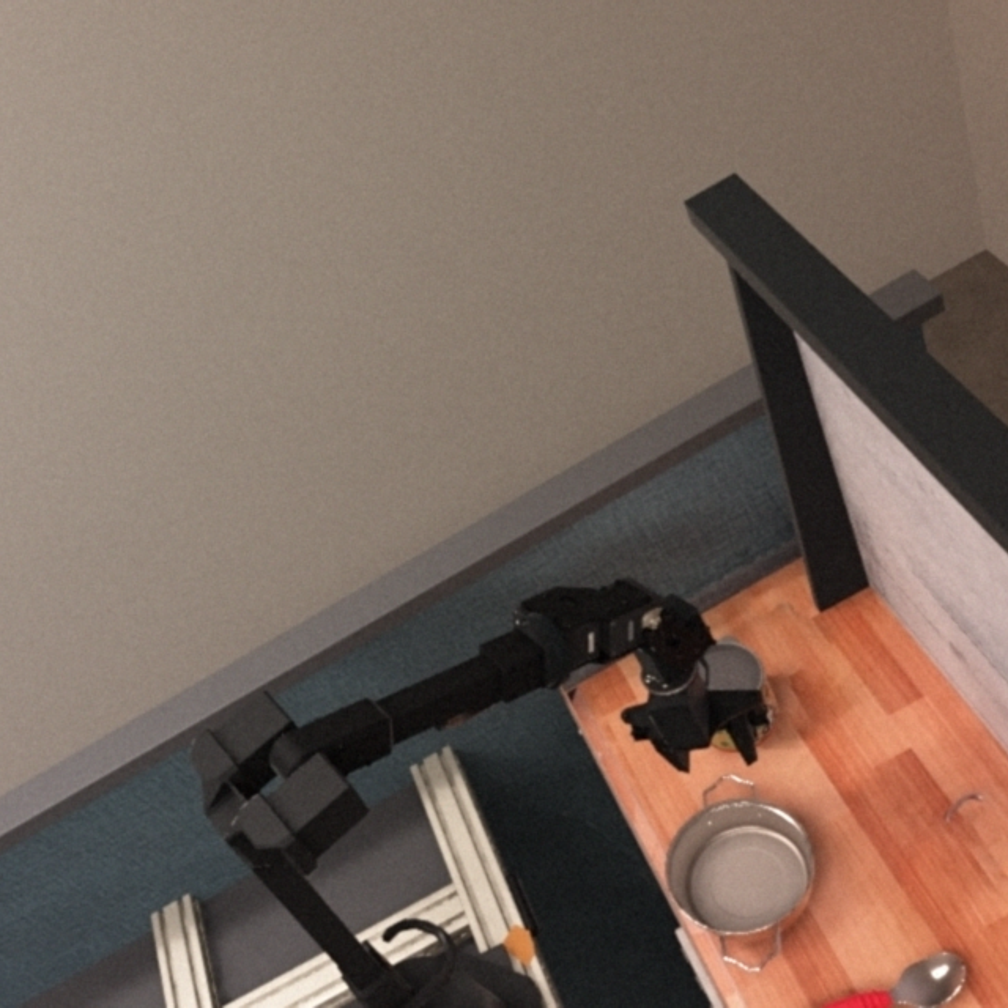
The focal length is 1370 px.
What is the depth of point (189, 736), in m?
1.085
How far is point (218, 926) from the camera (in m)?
1.202
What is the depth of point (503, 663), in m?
0.829
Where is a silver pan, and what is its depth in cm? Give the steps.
Pixel: (756, 885)
Endpoints: (683, 824), (796, 919)
Size in the image = √((796 - 683)² + (919 - 824)²) = 148 px
Physical size ≈ 10.8 cm
Depth = focal length · physical size / size in the image = 1370 · 10.8 / 148 = 100.0 cm
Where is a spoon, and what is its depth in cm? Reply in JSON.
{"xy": [919, 985], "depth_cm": 92.6}
